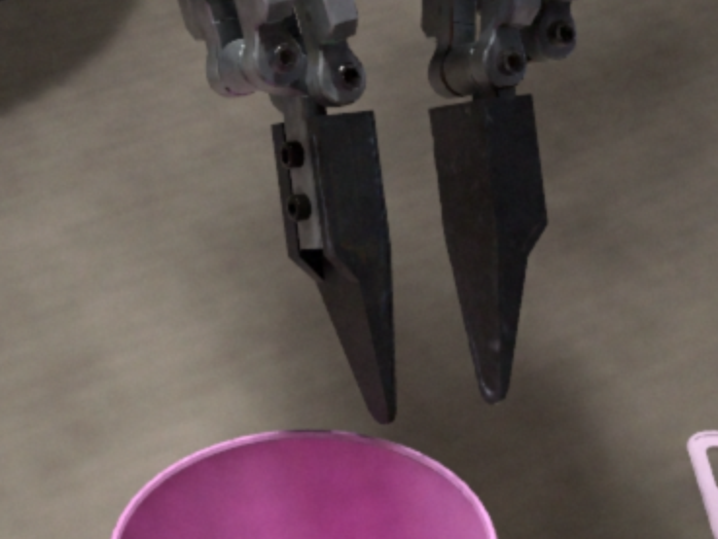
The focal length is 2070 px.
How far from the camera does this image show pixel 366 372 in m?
0.40

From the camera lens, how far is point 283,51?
37.8cm

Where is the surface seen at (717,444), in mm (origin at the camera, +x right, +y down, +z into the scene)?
(98, 48, 564)

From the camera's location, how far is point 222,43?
1.285ft

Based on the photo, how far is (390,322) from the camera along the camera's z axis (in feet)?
1.29

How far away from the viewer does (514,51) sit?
1.308ft

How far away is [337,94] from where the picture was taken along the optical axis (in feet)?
1.26

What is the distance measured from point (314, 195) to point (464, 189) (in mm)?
36

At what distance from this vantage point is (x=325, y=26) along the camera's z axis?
0.38 metres

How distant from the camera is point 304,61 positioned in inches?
15.26

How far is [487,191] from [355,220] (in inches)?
1.20

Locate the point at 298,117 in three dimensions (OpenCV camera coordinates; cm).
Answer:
(-1.1, -2.8, 39.1)

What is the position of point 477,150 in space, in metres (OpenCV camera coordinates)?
(0.023, -0.023, 0.403)

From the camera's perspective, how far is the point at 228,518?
457 millimetres
